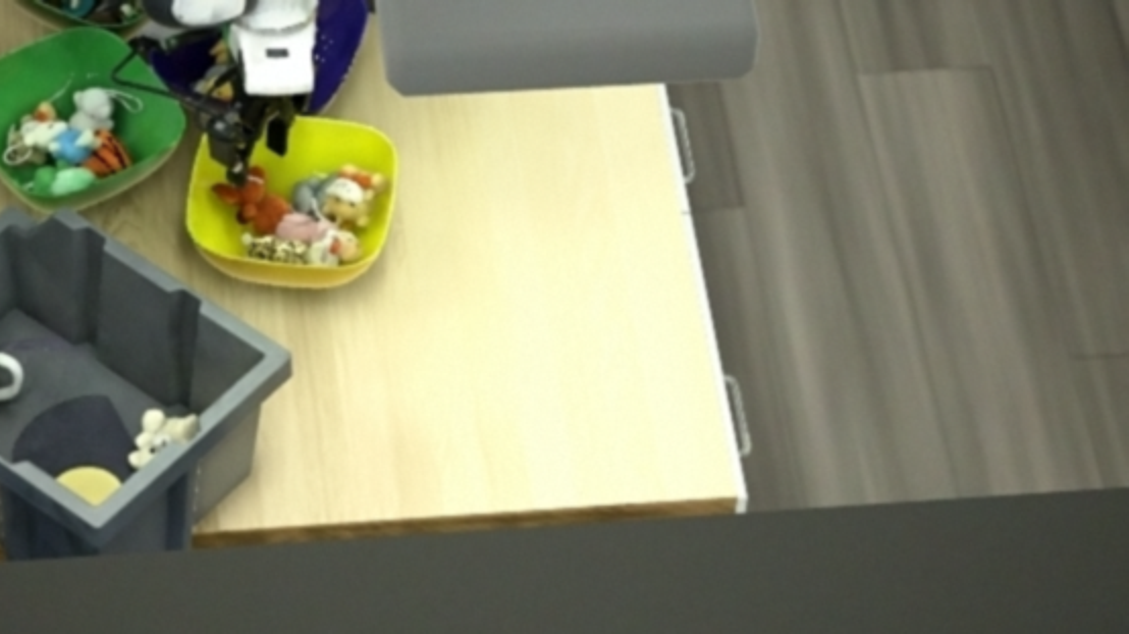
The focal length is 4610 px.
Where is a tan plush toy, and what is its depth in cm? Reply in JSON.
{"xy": [351, 210], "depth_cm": 450.2}
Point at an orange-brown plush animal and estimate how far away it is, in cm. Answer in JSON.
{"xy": [267, 204], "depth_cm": 452.0}
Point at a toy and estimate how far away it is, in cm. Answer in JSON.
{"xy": [68, 143], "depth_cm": 453.2}
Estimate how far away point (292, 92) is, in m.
4.297
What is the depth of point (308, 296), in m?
4.499
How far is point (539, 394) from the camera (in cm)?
443.0
